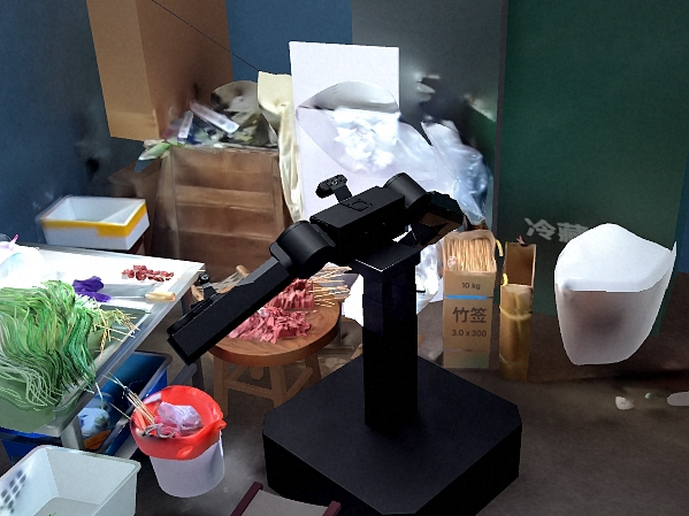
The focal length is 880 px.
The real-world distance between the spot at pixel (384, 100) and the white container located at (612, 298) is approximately 3.4 ft.
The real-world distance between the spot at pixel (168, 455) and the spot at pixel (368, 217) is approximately 3.1 ft.
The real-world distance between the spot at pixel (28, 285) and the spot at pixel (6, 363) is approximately 1.7 ft.
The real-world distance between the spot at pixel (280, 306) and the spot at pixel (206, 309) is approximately 2.7 ft.
